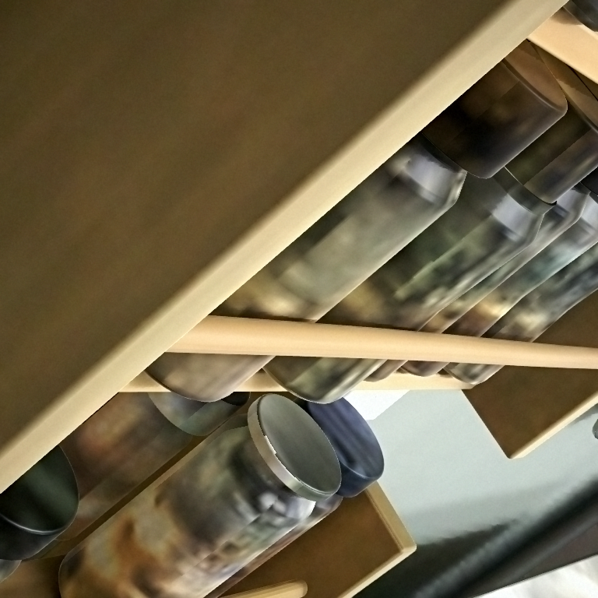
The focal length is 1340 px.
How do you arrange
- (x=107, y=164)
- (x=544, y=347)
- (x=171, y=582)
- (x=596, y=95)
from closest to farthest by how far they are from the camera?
1. (x=107, y=164)
2. (x=596, y=95)
3. (x=544, y=347)
4. (x=171, y=582)

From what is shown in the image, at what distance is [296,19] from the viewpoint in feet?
0.710

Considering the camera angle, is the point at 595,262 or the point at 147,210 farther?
the point at 595,262

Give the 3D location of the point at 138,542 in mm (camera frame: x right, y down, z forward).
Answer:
(-58, 88, 487)

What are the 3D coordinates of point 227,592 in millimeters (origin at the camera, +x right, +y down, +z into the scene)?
(-31, 127, 579)

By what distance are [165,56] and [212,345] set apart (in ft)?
0.222

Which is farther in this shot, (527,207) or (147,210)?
(527,207)

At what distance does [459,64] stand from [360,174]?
0.026 metres

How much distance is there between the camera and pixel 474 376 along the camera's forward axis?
0.483 metres

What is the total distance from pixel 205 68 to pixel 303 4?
0.067 feet

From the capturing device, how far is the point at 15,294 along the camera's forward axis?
9.51 inches

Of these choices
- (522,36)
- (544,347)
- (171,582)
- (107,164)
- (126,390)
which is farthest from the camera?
(171,582)

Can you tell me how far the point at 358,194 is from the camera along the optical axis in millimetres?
296

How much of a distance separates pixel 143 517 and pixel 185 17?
0.293m

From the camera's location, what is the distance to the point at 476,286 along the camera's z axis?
15.67 inches

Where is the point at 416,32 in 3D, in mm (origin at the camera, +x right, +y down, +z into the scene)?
(18, -41, 206)

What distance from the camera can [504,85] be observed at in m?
0.281

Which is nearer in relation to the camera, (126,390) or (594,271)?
(126,390)

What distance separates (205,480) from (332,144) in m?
0.280

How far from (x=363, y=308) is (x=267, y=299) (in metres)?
0.056

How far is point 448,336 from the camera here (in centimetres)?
37.8

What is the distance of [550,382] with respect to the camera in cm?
51.5

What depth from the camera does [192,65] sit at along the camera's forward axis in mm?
226
